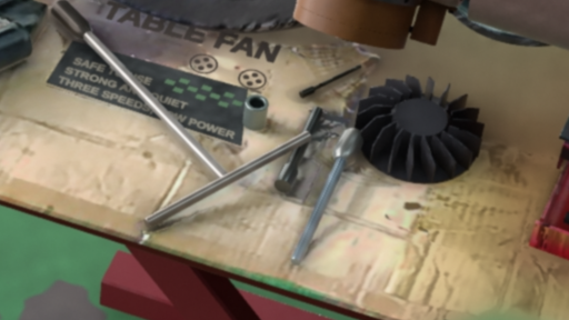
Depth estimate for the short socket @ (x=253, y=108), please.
About 2.16 meters.

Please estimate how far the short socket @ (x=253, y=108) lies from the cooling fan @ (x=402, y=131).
It comes to 0.15 meters.

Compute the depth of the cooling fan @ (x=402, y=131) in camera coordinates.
I'd say 2.15 meters.

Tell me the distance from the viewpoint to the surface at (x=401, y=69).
Somewhere near 2.26 meters.

